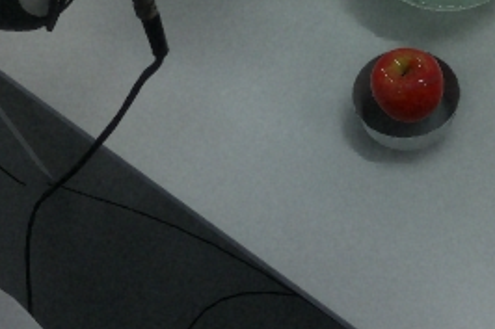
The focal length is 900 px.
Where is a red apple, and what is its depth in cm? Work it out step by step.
Pixel: (421, 77)
Edges: (406, 48), (406, 122)
Size in pixels = 122 − 48 = 74 px
Real size ≈ 8.1 cm
Depth = focal length × real size / size in pixels = 900 × 8.1 / 74 = 98.5 cm
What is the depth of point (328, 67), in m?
1.075
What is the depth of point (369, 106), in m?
1.030
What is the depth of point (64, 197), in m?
1.897
